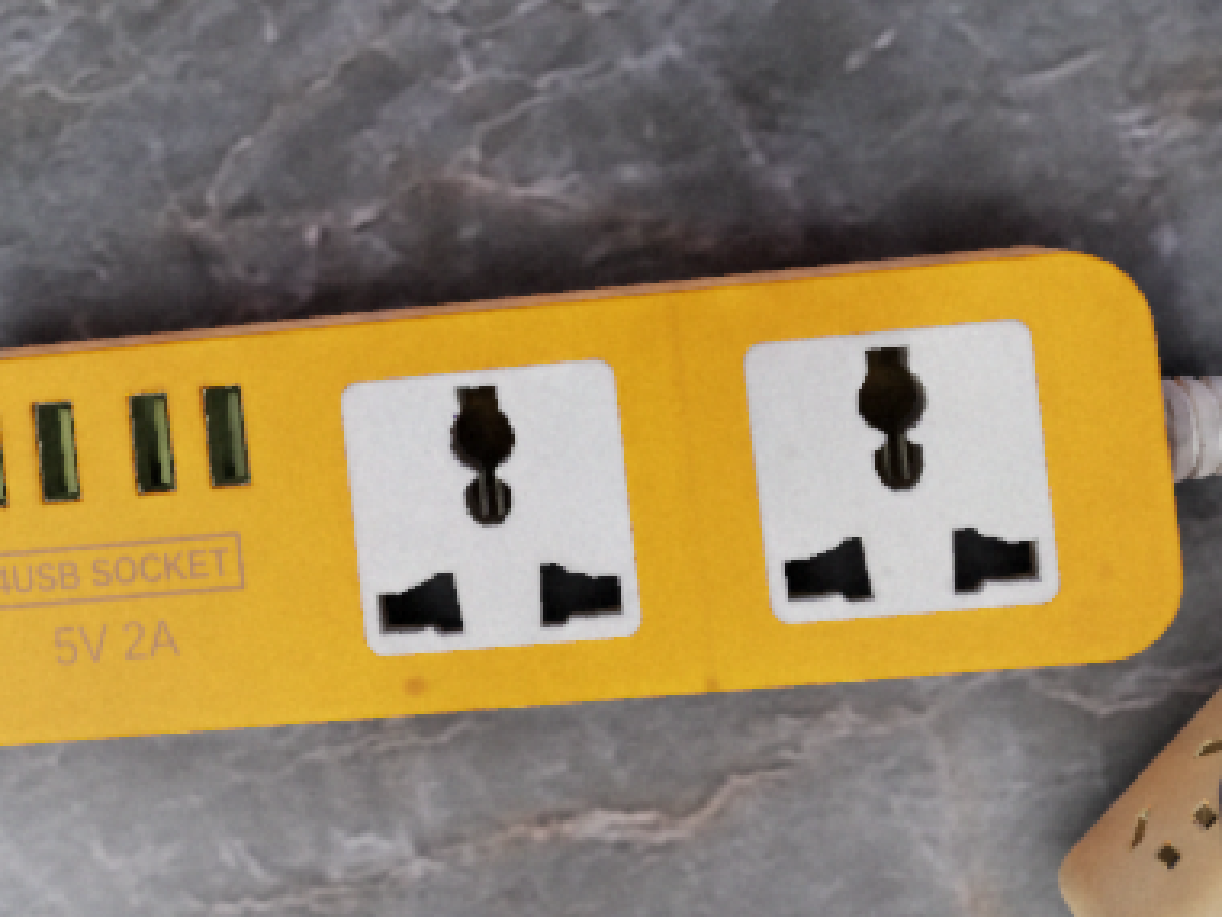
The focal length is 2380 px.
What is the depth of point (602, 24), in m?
0.322
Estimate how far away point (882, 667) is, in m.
0.285
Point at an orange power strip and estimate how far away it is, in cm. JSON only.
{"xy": [165, 481], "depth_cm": 30.0}
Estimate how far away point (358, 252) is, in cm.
32.6
